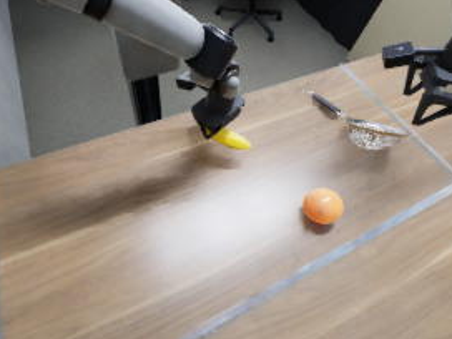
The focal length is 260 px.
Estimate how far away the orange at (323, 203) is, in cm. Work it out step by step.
True span ~ 7.1 cm
Edge pixels: (317, 222), (328, 189)
Span in pixels = sqrt((328 - 317)**2 + (222 - 189)**2) = 35 px
Distance = focal length * true span / span in pixels = 260 * 7.1 / 35 = 52.7 cm
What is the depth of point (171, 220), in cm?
56.0
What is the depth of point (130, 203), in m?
0.574
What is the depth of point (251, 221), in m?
0.569
